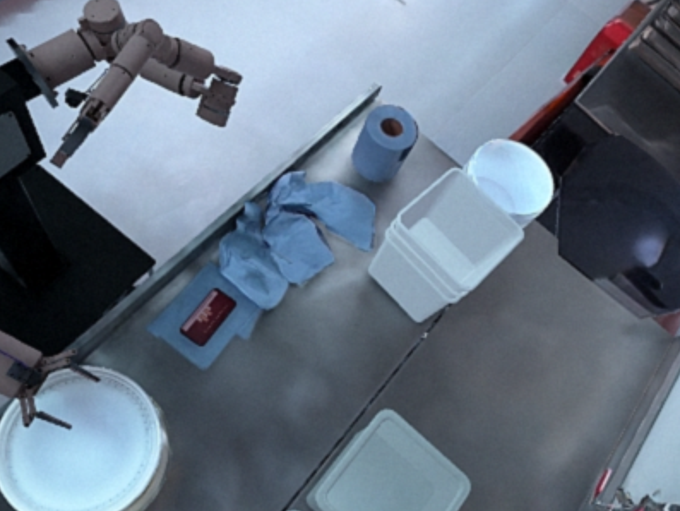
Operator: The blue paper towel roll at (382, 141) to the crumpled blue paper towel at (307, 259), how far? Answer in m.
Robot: Roughly 0.38 m in a straight line.
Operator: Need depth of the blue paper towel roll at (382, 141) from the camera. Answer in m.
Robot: 1.58 m or so.
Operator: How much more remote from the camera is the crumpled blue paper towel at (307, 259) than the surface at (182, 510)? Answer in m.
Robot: by 0.31 m
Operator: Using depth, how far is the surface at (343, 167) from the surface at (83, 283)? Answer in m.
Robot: That's roughly 0.99 m.
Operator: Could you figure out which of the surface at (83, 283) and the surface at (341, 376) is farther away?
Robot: Probably the surface at (83, 283).
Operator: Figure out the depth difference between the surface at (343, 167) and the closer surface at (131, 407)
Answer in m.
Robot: The surface at (343, 167) sits 0.61 m further back.
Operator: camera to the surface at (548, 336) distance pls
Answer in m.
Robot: 1.64 m or so.
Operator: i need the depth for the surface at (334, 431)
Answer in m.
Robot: Maybe 1.40 m.
